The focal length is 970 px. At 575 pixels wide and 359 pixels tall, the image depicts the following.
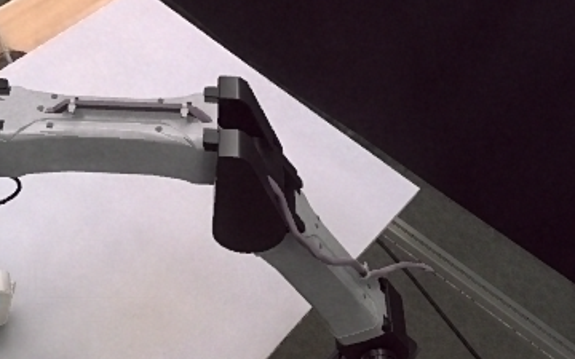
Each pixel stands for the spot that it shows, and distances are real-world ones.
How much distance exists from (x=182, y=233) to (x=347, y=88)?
1.22 m

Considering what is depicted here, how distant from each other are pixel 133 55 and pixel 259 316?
43.5cm

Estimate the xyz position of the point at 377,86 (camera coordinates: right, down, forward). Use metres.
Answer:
(0.205, -0.212, 2.285)

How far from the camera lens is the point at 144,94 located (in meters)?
1.30

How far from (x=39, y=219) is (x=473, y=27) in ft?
4.00

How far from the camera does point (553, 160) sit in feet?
7.10

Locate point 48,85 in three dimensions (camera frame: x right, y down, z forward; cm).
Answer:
(-31.1, -12.3, 125.6)

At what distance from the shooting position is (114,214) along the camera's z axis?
115.5 centimetres

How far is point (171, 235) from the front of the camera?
1.16m

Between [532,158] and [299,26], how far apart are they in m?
0.60

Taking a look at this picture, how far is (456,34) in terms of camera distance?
2.09 meters

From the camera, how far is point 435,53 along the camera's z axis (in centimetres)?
214.2

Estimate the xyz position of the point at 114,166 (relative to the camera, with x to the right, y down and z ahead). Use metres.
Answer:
(-0.141, -0.011, 0.784)

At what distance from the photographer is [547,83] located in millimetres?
2047

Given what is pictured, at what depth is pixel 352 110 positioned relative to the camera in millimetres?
2358

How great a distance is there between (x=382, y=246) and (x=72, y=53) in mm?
1067

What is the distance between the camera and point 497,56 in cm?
210.4

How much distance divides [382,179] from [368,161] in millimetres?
33
